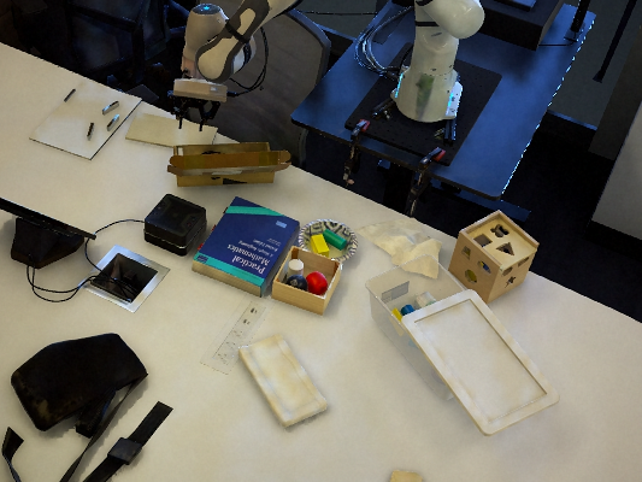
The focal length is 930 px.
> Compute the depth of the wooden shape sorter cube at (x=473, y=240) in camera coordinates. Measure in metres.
2.3
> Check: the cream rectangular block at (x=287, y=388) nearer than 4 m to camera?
Yes
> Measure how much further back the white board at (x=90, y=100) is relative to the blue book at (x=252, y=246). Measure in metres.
0.4
